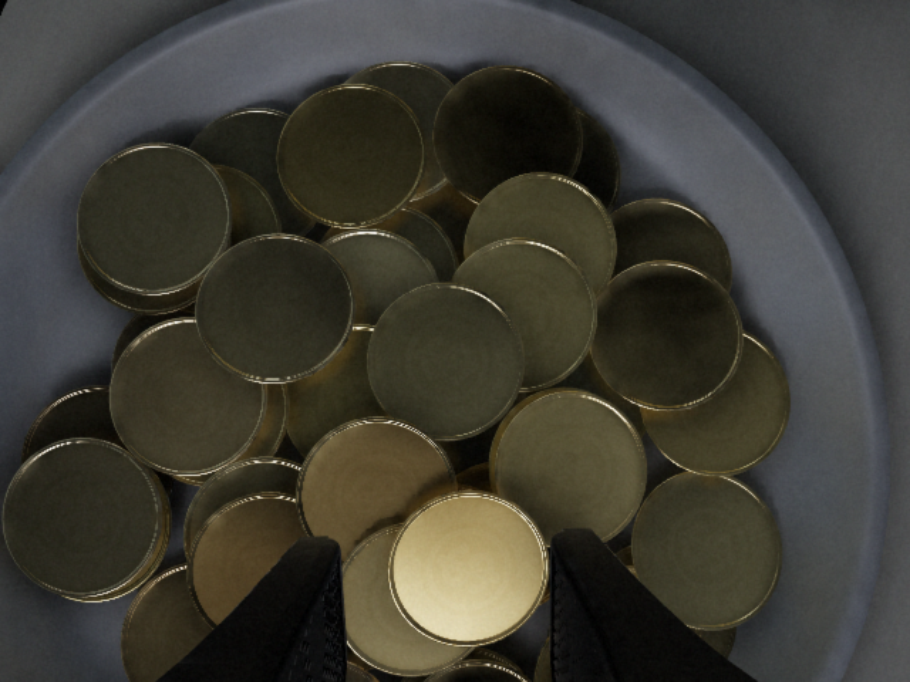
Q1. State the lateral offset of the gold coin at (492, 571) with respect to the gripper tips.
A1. Right 0.9 cm.

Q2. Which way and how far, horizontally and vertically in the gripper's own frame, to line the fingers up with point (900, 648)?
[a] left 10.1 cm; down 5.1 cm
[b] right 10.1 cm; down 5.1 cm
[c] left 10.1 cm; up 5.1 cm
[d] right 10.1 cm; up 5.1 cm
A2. b

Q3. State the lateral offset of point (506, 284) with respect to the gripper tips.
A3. Right 1.3 cm.

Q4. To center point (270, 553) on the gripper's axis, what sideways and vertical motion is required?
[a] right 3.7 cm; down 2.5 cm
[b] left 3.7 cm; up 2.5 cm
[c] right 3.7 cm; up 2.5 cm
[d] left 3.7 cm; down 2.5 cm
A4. d

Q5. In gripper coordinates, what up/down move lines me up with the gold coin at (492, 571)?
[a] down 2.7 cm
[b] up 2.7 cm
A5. a

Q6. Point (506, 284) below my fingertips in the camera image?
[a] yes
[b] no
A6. b

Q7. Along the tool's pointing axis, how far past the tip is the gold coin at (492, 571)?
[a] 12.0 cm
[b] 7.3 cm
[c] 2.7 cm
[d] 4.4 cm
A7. d

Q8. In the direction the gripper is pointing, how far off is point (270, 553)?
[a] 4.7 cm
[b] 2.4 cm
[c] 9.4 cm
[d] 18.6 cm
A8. a

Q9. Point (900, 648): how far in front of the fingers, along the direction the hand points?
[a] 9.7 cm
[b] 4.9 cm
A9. b

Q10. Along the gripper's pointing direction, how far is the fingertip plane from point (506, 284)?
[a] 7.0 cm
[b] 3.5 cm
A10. a

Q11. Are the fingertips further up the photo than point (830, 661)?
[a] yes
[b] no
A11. a

